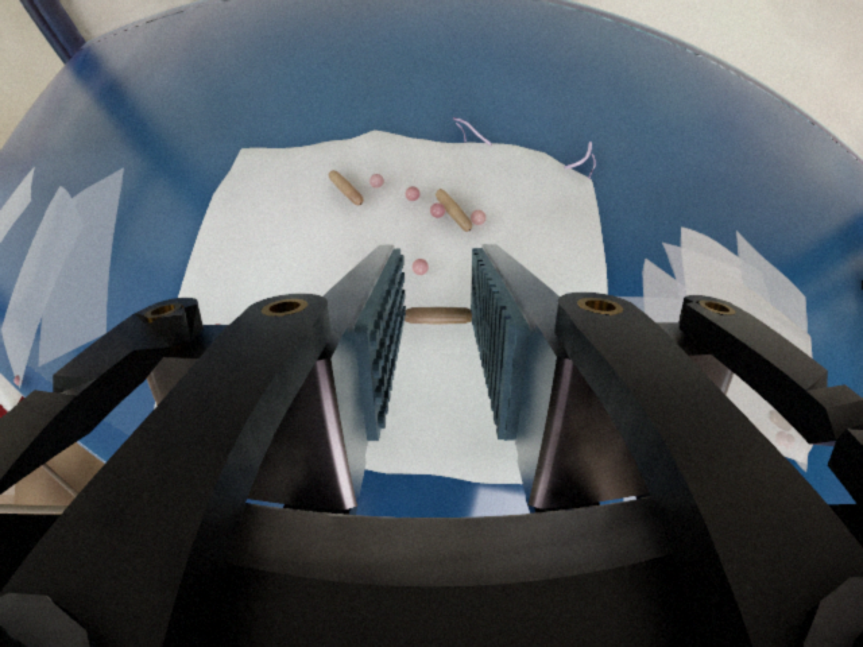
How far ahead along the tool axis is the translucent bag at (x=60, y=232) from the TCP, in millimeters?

Approximately 45 mm.

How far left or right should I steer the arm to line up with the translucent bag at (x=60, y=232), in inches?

8.9 in left, approximately.

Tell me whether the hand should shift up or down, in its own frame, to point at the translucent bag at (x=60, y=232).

Move up.

